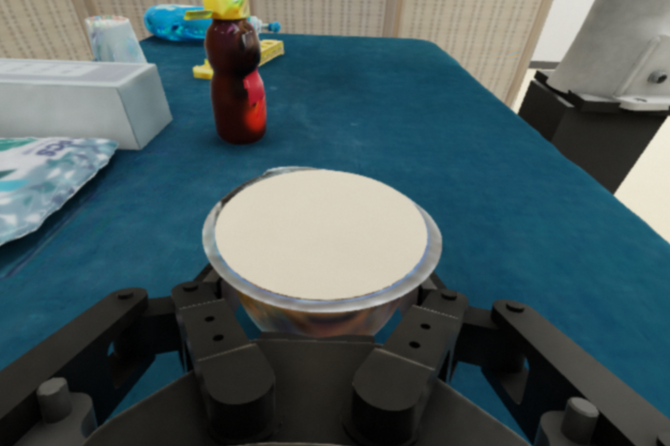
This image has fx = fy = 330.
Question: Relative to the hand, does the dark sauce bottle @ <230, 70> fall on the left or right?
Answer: left

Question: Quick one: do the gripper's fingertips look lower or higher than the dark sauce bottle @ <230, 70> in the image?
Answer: lower

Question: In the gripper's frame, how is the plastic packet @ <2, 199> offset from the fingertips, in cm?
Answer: left: 20.8 / up: 2.0 / forward: 6.4

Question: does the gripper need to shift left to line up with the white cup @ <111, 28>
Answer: yes

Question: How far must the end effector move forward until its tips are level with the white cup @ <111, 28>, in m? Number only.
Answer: 0.308

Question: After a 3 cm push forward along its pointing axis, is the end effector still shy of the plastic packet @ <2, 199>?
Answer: yes

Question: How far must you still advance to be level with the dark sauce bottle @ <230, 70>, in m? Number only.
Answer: 0.183

